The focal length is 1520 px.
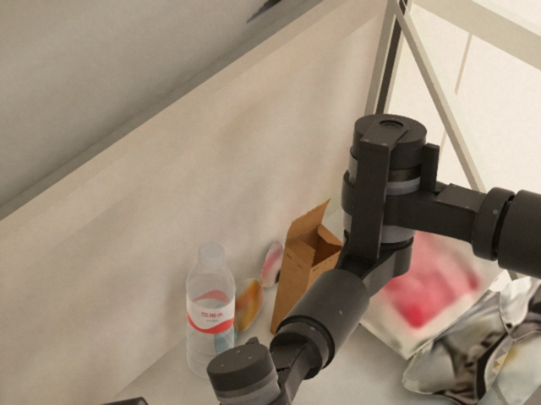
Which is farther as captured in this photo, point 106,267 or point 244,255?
point 244,255

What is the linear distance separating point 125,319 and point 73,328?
0.352 ft

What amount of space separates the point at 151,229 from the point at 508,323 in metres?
0.504

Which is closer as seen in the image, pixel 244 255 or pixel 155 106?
pixel 155 106

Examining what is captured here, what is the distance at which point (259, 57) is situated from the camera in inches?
68.08

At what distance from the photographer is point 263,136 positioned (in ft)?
6.011

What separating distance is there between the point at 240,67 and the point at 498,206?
37.2 centimetres

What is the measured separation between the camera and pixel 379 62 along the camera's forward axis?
199.1 centimetres

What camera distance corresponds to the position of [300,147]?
193.9cm

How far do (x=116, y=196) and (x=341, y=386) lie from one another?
1.515ft

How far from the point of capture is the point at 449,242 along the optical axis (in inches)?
80.50

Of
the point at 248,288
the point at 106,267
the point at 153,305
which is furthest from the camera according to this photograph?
the point at 248,288

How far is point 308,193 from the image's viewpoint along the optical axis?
2.040 metres

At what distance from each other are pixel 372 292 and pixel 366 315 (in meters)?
0.398

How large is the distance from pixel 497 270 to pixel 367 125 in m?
0.537

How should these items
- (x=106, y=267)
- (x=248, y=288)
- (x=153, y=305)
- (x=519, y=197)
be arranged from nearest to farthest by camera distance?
1. (x=519, y=197)
2. (x=106, y=267)
3. (x=153, y=305)
4. (x=248, y=288)

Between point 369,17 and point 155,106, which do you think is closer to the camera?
point 155,106

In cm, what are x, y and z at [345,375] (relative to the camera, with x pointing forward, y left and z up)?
(193.0, -9.5, -21.9)

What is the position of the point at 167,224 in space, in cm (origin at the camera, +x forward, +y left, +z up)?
(174.4, 11.8, -2.6)

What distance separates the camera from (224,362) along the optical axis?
130.3cm

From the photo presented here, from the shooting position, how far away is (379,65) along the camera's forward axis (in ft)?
6.540

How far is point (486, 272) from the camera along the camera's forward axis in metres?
2.007

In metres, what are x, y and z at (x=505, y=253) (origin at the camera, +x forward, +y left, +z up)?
(1.488, -0.229, -0.050)
